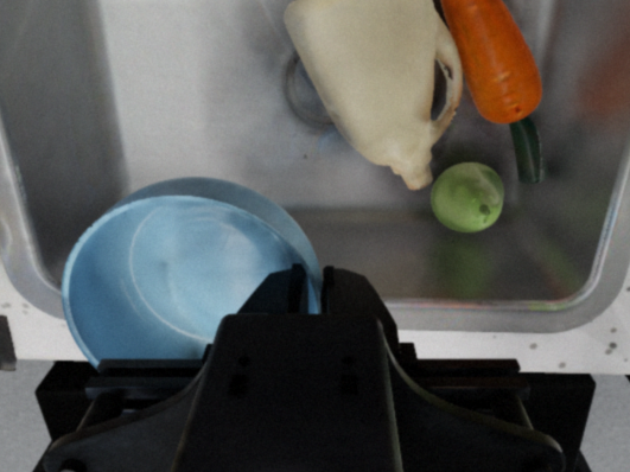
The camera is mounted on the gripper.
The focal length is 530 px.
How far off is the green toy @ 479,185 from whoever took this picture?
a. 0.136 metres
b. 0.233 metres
b
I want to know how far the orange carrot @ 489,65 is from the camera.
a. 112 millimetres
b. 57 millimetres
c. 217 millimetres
c
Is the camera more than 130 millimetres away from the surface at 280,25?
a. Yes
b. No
a
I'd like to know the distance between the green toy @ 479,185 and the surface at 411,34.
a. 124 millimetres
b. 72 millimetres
b
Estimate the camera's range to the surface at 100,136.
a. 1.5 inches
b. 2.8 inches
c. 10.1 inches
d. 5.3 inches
c
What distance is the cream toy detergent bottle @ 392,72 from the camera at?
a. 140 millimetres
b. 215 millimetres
b
